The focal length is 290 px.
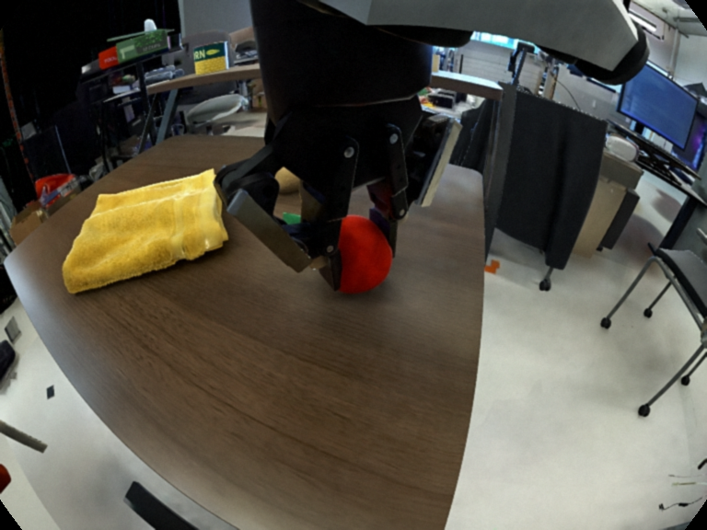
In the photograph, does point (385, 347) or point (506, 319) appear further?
point (506, 319)

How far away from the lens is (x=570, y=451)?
2.103 feet

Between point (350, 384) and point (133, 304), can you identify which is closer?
point (350, 384)

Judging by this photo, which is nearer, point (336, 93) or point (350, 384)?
point (336, 93)

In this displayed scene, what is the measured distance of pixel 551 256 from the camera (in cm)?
103.0

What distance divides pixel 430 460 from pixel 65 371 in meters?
0.262

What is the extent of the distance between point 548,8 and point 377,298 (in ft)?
0.633

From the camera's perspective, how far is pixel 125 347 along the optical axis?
16.1 centimetres

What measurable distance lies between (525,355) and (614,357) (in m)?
0.519

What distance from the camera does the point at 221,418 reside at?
0.137 m

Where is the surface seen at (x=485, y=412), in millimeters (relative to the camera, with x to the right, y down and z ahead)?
(421, 471, 785)

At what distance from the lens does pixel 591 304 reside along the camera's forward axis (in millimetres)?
1114

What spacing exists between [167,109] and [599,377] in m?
1.668

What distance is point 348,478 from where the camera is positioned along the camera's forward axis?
0.118 meters

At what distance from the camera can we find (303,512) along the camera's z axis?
0.103 m

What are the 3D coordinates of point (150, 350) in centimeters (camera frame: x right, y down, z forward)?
(-14.1, 5.9, 16.3)

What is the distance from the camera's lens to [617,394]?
75.8 cm
